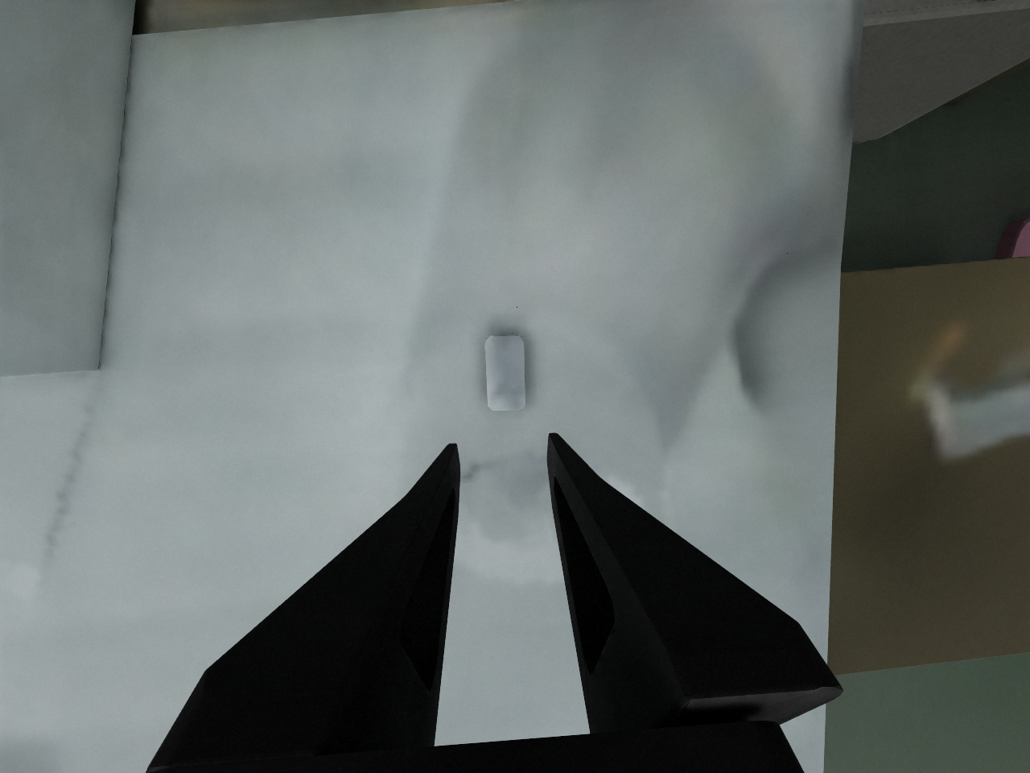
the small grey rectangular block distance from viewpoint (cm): 15.2
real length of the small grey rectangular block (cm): 3.8
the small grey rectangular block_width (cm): 1.9
